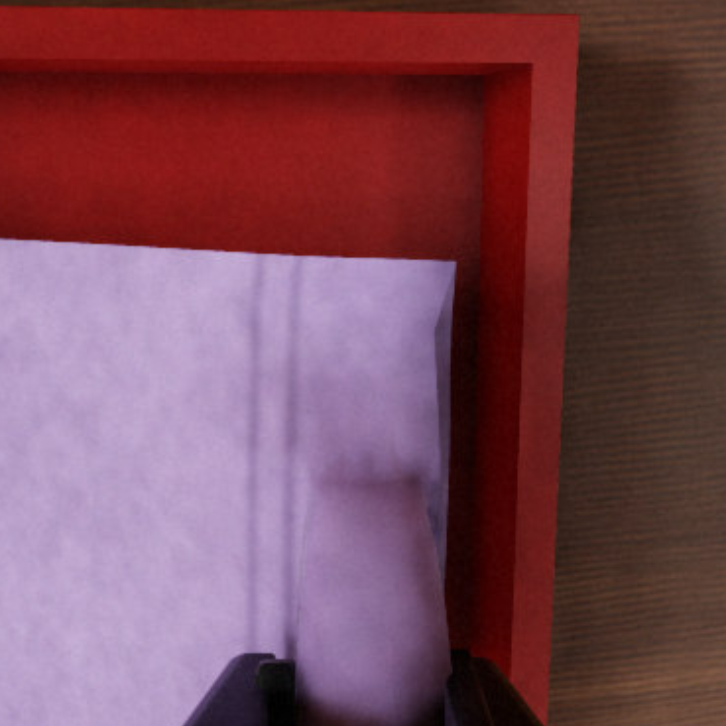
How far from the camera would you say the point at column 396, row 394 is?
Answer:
approx. 3.7 inches
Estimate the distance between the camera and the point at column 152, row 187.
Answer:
approx. 8.1 inches
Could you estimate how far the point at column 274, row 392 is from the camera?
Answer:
approx. 3.8 inches
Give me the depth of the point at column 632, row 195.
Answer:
approx. 8.8 inches
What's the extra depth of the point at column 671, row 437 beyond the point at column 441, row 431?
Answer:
approx. 5.6 inches
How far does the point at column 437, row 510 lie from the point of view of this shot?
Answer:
approx. 3.7 inches
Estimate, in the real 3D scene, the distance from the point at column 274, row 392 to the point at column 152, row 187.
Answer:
approx. 4.7 inches
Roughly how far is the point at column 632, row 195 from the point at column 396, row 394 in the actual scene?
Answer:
approx. 5.7 inches
